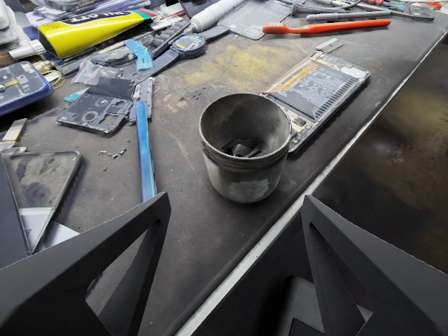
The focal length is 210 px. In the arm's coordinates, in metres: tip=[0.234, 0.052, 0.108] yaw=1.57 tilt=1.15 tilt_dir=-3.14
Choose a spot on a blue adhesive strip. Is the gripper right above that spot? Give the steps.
Blue adhesive strip: pixel (140, 50)
Going straight down, the gripper lands at: (236, 226)
Offset right in the image: about -0.130 m
Offset up in the image: about 0.222 m
Image right, in the arm's axes = (cos(yaw), sin(yaw)) = (cos(1.57), sin(1.57)) = (0.001, 1.000)
Image up, in the arm's axes = (-sin(yaw), cos(yaw)) = (-1.000, 0.001)
Move = offset right * image right + offset up * image up = -0.130 * (0.001, 1.000) + 0.222 * (-1.000, 0.001) = (-0.222, -0.130) m
New position = tip + move = (0.234, 0.052) + (-0.222, -0.130) = (0.012, -0.078) m
Length of the move = sqrt((-0.222)^2 + (-0.130)^2) = 0.257 m
Lined up (within 0.02 m)? 0.257 >= 0.02, so no
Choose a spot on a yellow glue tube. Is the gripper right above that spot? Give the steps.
Yellow glue tube: pixel (82, 36)
Going straight down, the gripper lands at: (236, 226)
Offset right in the image: about -0.193 m
Offset up in the image: about 0.217 m
Image right, in the arm's axes = (cos(yaw), sin(yaw)) = (cos(1.57), sin(1.57)) = (0.001, 1.000)
Image up, in the arm's axes = (-sin(yaw), cos(yaw)) = (-1.000, 0.001)
Move = offset right * image right + offset up * image up = -0.193 * (0.001, 1.000) + 0.217 * (-1.000, 0.001) = (-0.217, -0.193) m
New position = tip + move = (0.234, 0.052) + (-0.217, -0.193) = (0.017, -0.141) m
Length of the move = sqrt((-0.217)^2 + (-0.193)^2) = 0.290 m
Lined up (within 0.02 m)? 0.290 >= 0.02, so no
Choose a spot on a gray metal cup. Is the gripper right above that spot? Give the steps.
Gray metal cup: pixel (246, 114)
Going straight down, the gripper lands at: (236, 226)
Offset right in the image: about 0.006 m
Offset up in the image: about 0.074 m
Image right, in the arm's axes = (cos(yaw), sin(yaw)) = (cos(1.57), sin(1.57)) = (0.001, 1.000)
Image up, in the arm's axes = (-sin(yaw), cos(yaw)) = (-1.000, 0.001)
Move = offset right * image right + offset up * image up = 0.006 * (0.001, 1.000) + 0.074 * (-1.000, 0.001) = (-0.074, 0.006) m
New position = tip + move = (0.234, 0.052) + (-0.074, 0.006) = (0.160, 0.058) m
Length of the move = sqrt((-0.074)^2 + 0.006^2) = 0.074 m
Lined up (within 0.02 m)? 0.074 >= 0.02, so no
